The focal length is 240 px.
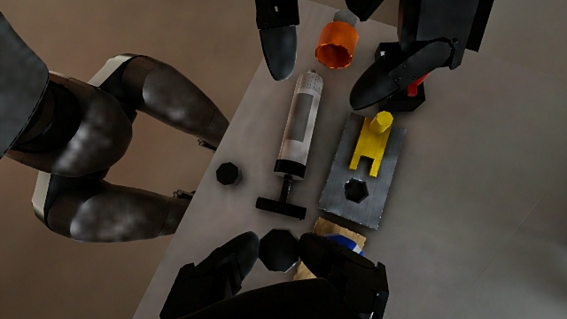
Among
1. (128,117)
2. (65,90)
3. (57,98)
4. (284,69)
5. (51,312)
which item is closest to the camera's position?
(284,69)

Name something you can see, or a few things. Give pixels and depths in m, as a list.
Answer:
- dust cap (280, 245): 0.164 m
- grey rectangular block (355, 165): 0.278 m

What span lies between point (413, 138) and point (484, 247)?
0.147m

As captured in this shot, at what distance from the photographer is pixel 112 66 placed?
1.239 feet

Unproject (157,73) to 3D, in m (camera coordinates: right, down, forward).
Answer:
(-0.207, -0.140, 0.389)

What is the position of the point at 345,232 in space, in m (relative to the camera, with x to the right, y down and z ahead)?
(0.070, 0.082, 0.266)

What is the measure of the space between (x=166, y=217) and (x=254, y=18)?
3.809 ft

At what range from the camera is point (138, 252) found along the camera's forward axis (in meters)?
1.024

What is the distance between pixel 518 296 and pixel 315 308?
0.322 meters

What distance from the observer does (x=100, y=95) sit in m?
0.326

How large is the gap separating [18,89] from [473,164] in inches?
19.42

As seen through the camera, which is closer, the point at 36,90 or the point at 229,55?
the point at 36,90

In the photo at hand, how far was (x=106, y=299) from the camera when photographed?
38.98 inches

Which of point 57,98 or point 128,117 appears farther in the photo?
point 128,117

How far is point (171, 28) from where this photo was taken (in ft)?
4.173

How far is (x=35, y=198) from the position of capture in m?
0.351

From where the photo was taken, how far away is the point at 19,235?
42.39 inches

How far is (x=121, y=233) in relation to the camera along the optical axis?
0.404m
